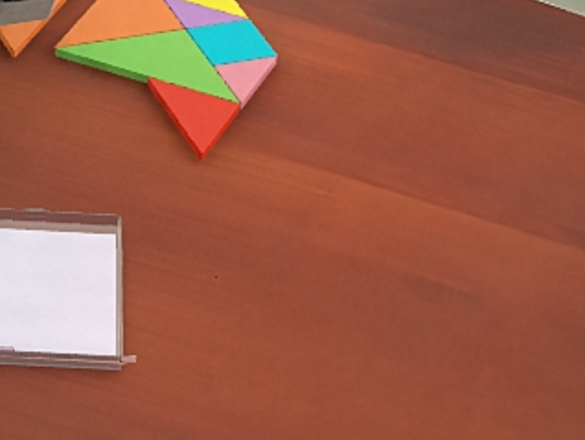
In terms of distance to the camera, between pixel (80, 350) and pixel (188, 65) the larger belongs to pixel (188, 65).
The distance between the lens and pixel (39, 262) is five feet.
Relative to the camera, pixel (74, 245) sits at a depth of five feet.
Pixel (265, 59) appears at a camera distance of five feet.
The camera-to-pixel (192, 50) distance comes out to five feet.
